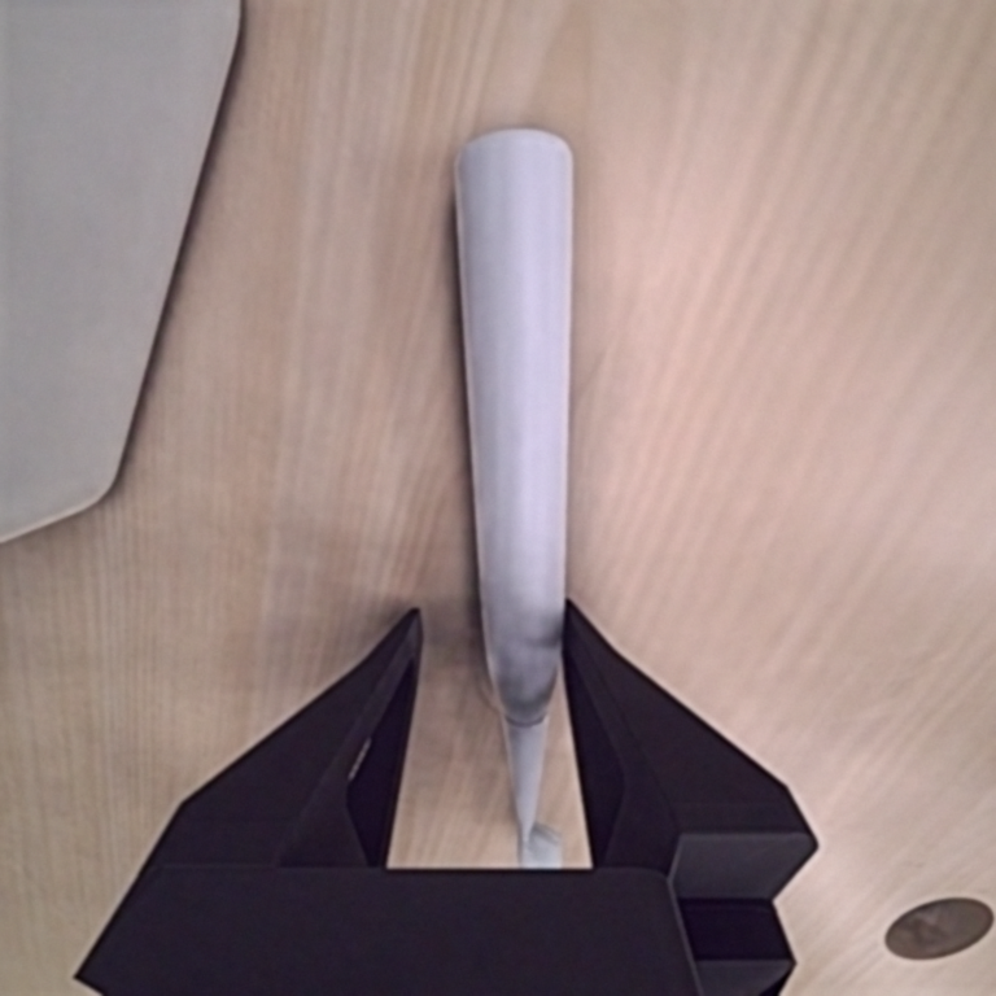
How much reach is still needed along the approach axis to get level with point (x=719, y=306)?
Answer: Still 0.7 inches.
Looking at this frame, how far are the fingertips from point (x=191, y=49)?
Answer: The gap is 5.8 inches.
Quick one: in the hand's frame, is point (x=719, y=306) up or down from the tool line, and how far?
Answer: Should be 3.6 inches up.
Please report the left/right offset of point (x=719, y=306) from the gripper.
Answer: Maybe 2.4 inches to the right.
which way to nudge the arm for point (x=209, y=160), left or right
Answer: Easy: left.
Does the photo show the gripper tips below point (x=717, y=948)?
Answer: No.
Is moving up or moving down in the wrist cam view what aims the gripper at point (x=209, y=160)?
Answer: Go up to aim at point (x=209, y=160).
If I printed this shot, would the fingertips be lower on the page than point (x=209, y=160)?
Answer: Yes.
